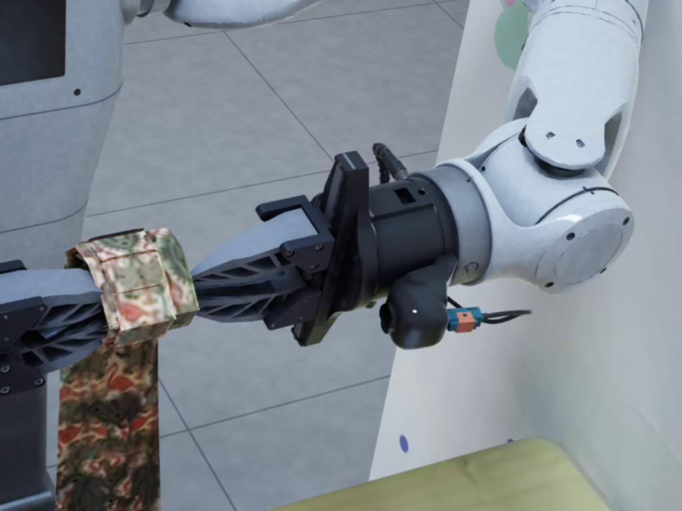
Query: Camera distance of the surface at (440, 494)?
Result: about 1.26 m
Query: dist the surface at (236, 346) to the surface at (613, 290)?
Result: about 1.33 m
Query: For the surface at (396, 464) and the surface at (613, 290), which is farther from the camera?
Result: the surface at (396, 464)
